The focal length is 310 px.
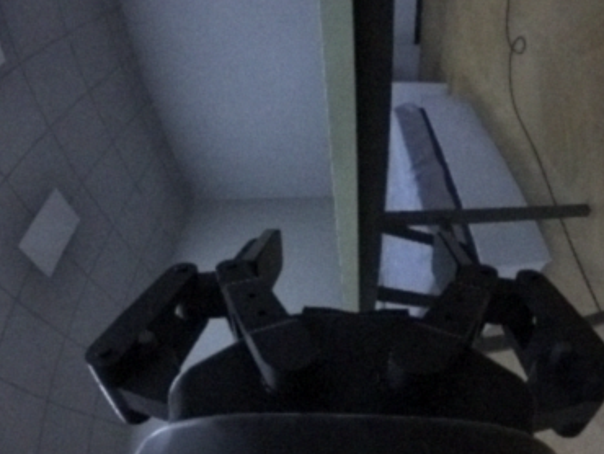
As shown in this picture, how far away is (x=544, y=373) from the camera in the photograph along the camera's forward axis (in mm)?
57

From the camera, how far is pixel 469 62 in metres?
1.449

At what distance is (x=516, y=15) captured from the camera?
847 millimetres

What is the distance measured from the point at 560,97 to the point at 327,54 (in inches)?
42.95

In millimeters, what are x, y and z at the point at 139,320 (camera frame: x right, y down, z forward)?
(-48, 28, 80)

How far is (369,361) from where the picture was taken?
66 millimetres

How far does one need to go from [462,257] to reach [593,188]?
945mm

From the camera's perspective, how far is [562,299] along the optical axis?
72 mm

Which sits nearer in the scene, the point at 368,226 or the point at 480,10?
the point at 368,226

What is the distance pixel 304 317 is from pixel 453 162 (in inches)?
54.18

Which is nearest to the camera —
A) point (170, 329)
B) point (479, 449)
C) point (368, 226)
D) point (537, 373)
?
point (479, 449)

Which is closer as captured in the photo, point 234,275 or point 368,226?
point 234,275

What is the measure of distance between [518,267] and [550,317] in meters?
1.115

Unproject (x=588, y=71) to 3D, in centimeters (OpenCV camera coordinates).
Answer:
(83.2, -44.5, 54.2)

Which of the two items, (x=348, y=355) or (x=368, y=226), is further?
(x=368, y=226)

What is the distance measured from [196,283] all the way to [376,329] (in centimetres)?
6.7

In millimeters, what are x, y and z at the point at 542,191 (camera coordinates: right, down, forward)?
(898, -114, 910)

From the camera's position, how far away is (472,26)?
1299 mm

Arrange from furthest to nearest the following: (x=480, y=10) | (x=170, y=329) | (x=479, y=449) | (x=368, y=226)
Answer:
1. (x=480, y=10)
2. (x=368, y=226)
3. (x=170, y=329)
4. (x=479, y=449)

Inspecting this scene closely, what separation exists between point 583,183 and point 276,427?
1.080 m

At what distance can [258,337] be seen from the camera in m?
0.065

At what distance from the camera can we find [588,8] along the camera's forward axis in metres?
0.448

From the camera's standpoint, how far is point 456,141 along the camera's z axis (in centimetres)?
133.8
